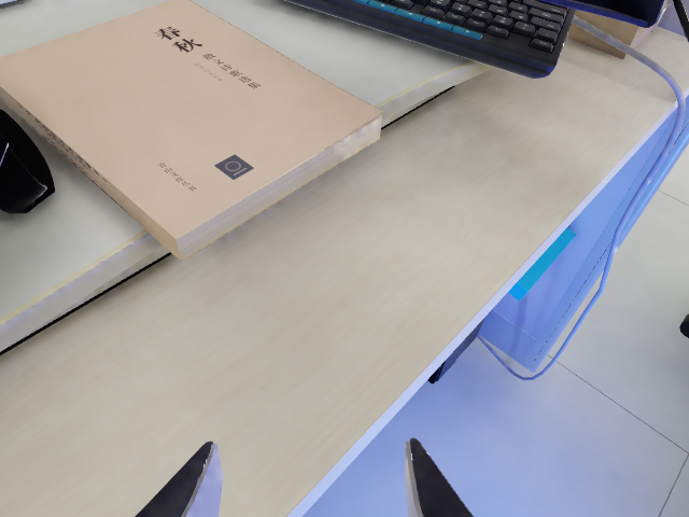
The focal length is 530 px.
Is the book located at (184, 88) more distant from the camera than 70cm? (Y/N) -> N
